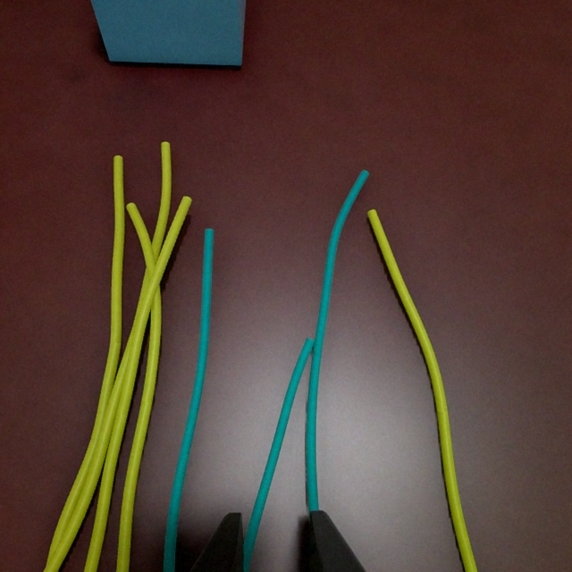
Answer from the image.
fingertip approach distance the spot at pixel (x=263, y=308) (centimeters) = 4.3
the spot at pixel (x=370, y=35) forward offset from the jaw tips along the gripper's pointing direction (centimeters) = 11.1
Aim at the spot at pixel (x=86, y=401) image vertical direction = up
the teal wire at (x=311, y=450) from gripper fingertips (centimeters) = 2.0
